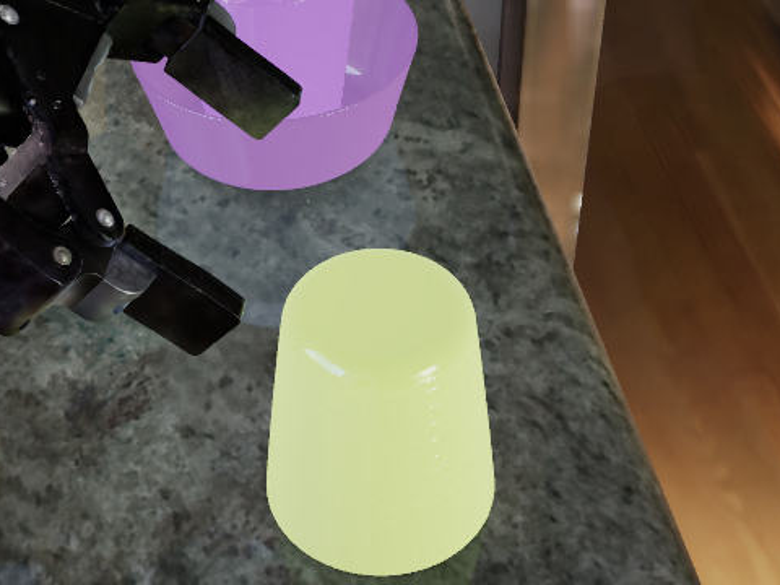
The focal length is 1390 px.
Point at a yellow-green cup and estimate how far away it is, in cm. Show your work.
Location: (385, 494)
Endpoints: (380, 249), (380, 574)
Size in the image = 574 - 249 = 325 px
Physical size: about 10.3 cm
Distance = focal length * physical size / size in the image = 1390 * 10.3 / 325 = 44.1 cm
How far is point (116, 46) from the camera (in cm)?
40.0
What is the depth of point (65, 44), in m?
0.36
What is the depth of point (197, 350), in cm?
36.0
